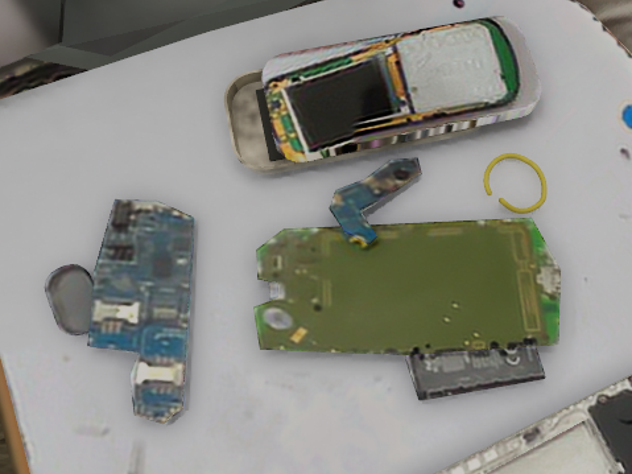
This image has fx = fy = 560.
From where this photo was taken, how far away is the grey oval cover located at (61,291)?
1. 157mm
2. 227mm
2.

Give me the width of the grey oval cover located at (61,291), please.
18mm.

What would you say the width of the large green circuit board located at (313,303) is?
1. 55mm
2. 95mm
3. 161mm
4. 275mm
1.

Work out how long the opened phone component located at (487,71) is.
1. 119mm
2. 69mm
1.

Between the two, the grey oval cover located at (61,291) and the large green circuit board located at (313,303), which is the larger?
1. the large green circuit board
2. the grey oval cover
1.

